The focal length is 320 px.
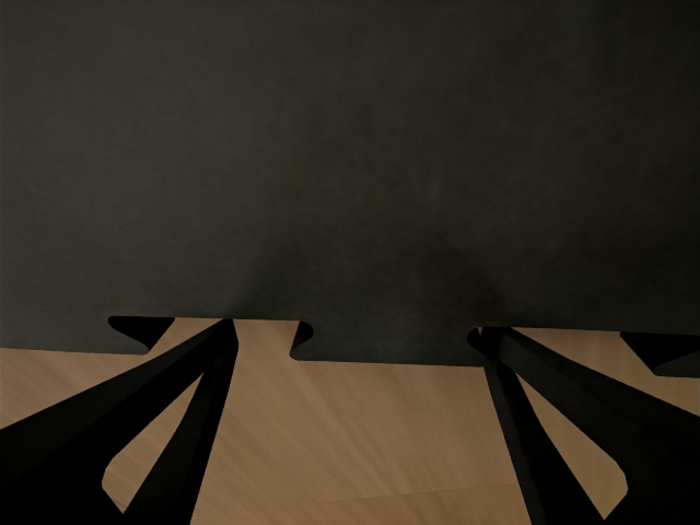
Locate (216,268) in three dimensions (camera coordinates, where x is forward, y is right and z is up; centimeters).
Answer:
(9.1, -3.9, -0.2)

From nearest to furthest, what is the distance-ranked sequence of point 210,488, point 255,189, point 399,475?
point 255,189 < point 399,475 < point 210,488

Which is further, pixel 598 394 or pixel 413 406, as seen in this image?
pixel 413 406

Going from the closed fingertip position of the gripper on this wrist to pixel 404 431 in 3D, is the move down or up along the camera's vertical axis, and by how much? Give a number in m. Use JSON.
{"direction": "down", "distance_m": 0.077}

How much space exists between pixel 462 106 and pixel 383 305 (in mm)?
56

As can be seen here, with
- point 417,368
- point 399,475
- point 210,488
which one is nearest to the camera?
point 417,368

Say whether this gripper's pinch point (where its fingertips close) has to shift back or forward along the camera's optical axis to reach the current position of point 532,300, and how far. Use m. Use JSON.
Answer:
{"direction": "back", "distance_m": 0.028}

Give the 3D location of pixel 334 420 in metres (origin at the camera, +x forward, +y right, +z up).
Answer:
(0.190, -0.010, -0.095)

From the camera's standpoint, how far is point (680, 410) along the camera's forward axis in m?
0.059

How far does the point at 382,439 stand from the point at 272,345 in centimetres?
9.9

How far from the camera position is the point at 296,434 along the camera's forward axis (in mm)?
201

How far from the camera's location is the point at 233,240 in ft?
0.282

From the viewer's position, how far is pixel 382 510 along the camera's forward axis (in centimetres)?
25.4

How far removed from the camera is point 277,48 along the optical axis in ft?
0.202

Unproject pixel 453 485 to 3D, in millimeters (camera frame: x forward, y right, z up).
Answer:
(224, 73, -157)

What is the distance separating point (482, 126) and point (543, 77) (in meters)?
0.013

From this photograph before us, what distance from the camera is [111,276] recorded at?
0.313 feet

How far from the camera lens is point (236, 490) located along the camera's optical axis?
251 millimetres

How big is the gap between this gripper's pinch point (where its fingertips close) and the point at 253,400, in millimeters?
105

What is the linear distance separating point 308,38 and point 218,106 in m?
0.024

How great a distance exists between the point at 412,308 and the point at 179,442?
0.079 m

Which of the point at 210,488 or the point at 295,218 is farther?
the point at 210,488

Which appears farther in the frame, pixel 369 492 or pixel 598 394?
pixel 369 492

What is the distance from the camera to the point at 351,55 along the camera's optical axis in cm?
6.1

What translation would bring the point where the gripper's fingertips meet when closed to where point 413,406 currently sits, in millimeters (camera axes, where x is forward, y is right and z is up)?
(60, 33, -55)

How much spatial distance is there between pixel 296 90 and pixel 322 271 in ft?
0.149

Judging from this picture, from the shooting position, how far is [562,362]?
7.8 centimetres
